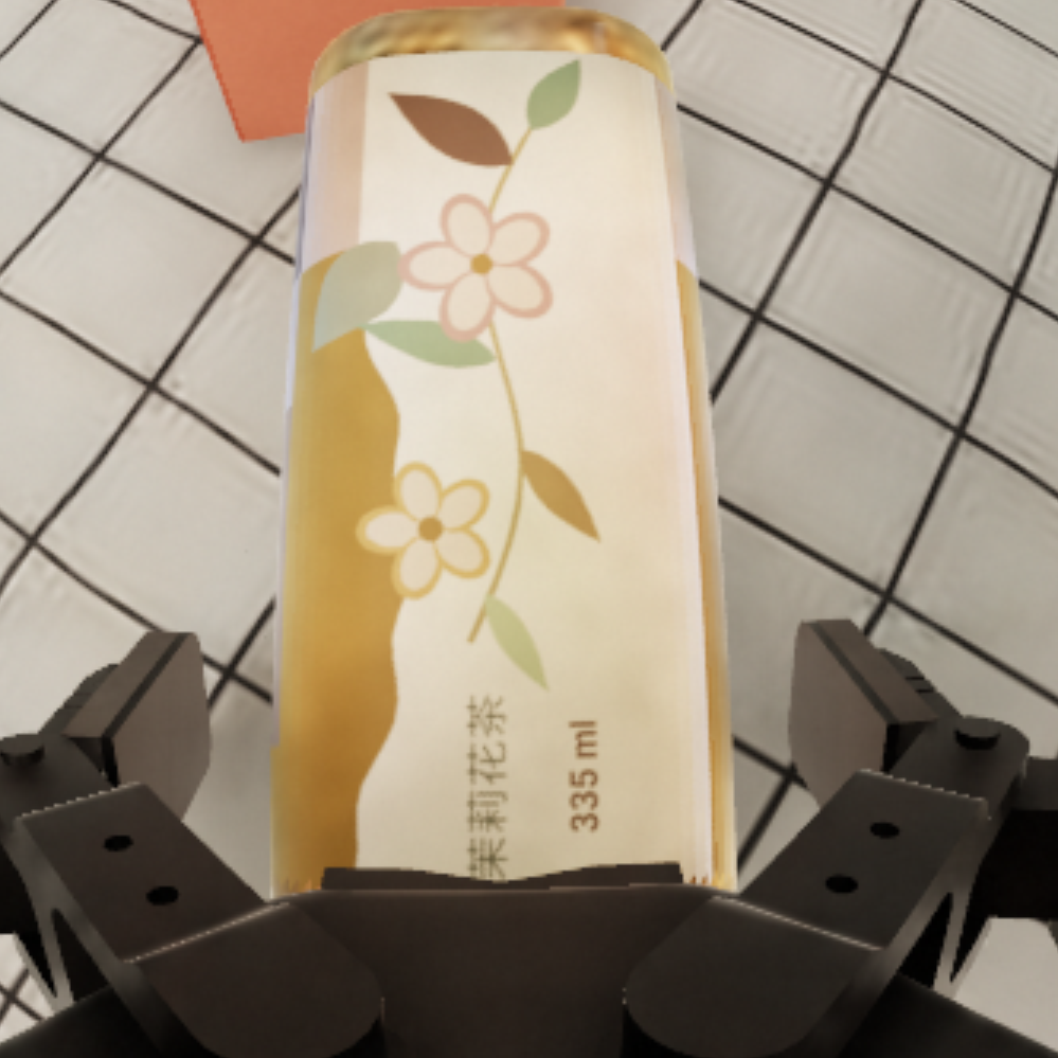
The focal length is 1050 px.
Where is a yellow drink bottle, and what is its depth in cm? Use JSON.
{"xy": [452, 230], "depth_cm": 14.0}
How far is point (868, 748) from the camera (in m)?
0.112
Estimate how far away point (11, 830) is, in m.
0.086
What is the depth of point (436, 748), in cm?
11.8
